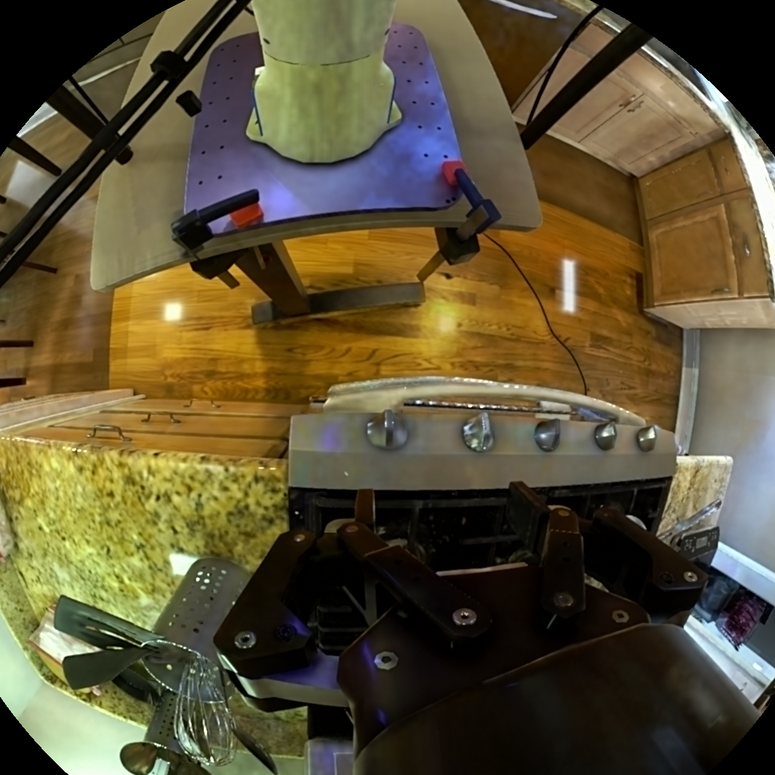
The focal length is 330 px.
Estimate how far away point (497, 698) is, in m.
0.03
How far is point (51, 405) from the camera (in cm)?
63.7
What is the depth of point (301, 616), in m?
0.09
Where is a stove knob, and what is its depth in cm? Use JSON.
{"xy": [382, 435], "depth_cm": 39.4}
